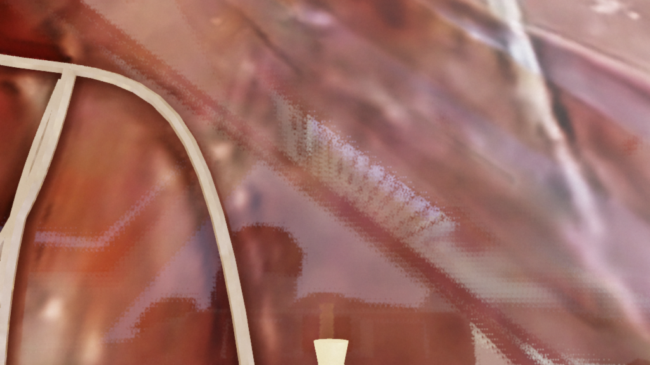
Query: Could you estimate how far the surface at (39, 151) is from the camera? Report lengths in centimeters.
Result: 14.8 cm
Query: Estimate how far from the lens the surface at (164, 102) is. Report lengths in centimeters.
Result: 15.6 cm
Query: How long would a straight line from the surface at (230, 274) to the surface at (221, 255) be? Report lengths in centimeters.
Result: 0.8 cm
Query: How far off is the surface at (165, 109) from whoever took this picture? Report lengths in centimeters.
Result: 15.4 cm
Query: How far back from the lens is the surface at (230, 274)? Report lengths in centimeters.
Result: 13.5 cm
